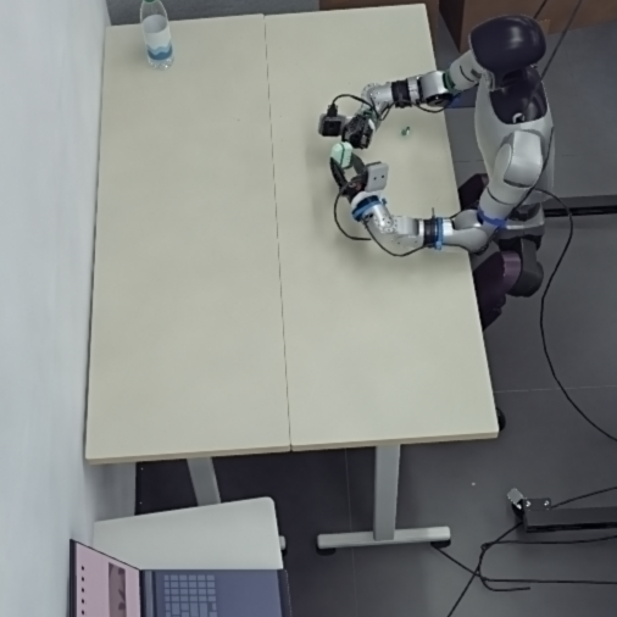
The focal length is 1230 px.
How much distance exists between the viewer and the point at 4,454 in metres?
1.781

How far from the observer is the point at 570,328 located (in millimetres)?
3404

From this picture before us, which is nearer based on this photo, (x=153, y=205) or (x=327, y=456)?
(x=153, y=205)

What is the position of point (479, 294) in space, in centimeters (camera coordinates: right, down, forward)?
(37.7, -3.1, 272.9)

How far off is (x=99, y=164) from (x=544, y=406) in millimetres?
1336

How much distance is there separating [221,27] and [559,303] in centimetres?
121.7

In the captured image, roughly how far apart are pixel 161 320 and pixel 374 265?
1.520ft

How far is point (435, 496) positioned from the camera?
314.2 cm

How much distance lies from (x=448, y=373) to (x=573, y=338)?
103.4cm

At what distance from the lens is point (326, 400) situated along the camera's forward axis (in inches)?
95.64

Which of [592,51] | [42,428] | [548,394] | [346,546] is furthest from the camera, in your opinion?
[592,51]

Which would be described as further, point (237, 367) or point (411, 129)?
point (411, 129)

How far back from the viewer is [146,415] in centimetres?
242.0

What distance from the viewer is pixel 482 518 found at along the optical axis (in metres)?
3.106

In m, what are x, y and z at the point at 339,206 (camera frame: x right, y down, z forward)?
(0.068, -0.223, 2.694)

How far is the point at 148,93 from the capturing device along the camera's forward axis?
290.3cm

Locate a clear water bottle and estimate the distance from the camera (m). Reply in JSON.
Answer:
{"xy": [161, 51], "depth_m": 2.886}

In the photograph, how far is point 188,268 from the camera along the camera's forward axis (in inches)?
102.85
